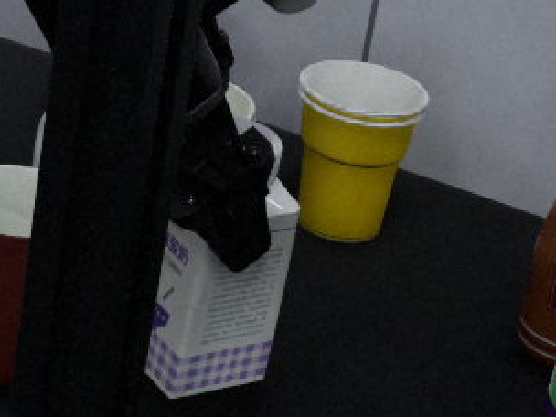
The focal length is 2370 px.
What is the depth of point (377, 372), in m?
1.25
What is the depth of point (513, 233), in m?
1.42
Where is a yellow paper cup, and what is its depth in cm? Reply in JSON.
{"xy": [363, 152], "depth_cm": 133.7}
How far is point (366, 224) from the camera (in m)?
1.37
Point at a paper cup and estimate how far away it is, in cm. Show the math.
Pixel: (372, 92)
Opposite edges: (300, 80), (427, 102)
Size in the image = √((427 − 300)² + (102 − 80)²) = 129 px
Real size ≈ 7.4 cm
Depth = focal length × real size / size in the image = 2370 × 7.4 / 129 = 136.0 cm
